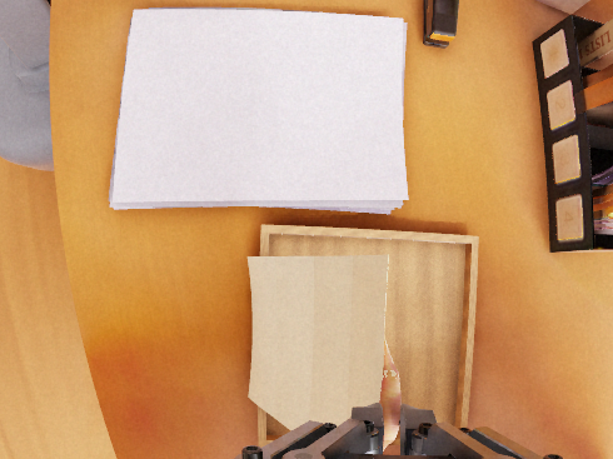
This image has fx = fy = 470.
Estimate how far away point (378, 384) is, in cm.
24.2
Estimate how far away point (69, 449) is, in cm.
113.0
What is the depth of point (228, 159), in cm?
44.9
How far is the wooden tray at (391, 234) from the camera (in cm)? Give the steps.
Real size ≈ 22.4 cm
Edges: (261, 228), (475, 239)
Size in the image = sqrt((475 - 261)^2 + (239 - 228)^2) = 214 px
Distance = focal length * real size / size in the image = 470 * 22.4 / 214 = 49.2 cm
